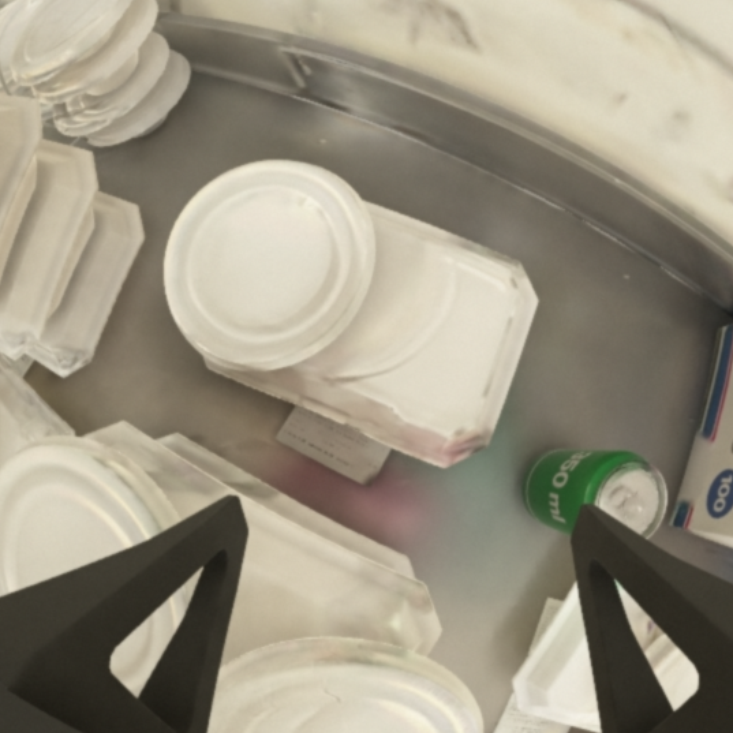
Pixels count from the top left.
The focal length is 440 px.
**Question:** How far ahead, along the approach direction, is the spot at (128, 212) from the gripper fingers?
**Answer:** 24.6 centimetres

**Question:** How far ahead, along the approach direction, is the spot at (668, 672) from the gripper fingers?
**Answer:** 3.0 centimetres

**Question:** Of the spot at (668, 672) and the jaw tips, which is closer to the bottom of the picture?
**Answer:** The spot at (668, 672)

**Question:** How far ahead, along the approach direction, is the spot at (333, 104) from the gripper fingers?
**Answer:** 38.4 centimetres

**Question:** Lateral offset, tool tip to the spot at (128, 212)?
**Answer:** Left: 24.7 centimetres

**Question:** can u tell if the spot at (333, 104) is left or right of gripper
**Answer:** Left

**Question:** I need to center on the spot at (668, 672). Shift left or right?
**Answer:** Right

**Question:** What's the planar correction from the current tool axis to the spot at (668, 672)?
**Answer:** Right: 17.3 centimetres and down: 20.5 centimetres

